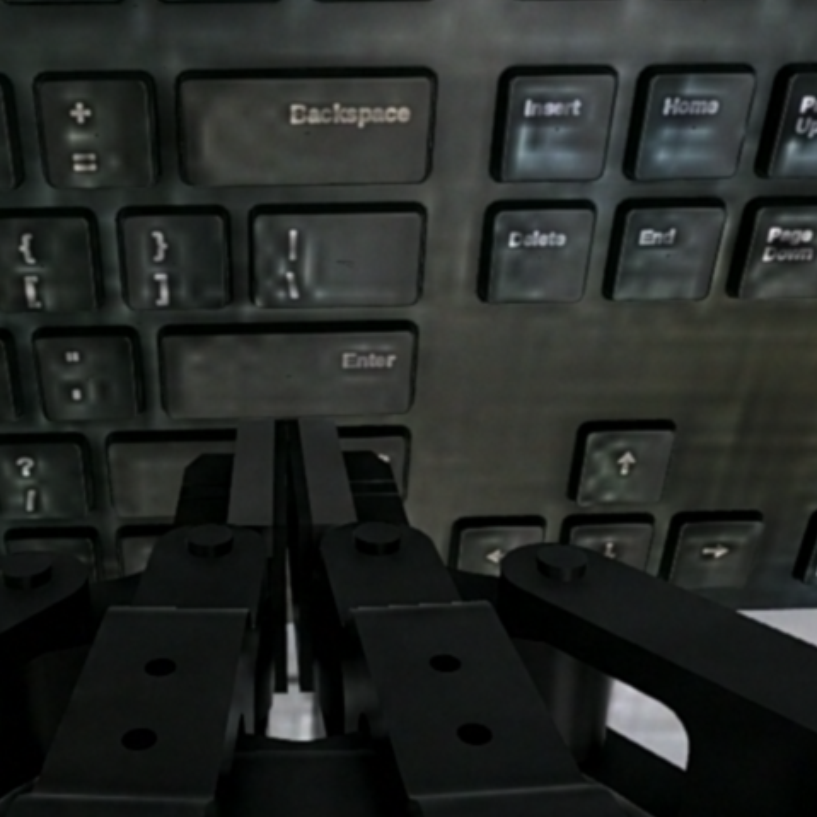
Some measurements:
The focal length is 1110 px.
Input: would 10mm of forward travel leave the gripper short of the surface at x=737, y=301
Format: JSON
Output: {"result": true}
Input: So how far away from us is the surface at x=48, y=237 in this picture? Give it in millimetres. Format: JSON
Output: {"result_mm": 157}
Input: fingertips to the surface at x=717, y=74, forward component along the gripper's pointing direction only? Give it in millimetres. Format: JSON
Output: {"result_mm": 13}
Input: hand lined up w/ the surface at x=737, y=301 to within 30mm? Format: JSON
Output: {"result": false}
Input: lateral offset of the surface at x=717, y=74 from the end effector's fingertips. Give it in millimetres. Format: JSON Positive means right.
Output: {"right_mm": 58}
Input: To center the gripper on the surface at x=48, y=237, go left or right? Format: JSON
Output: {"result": "left"}
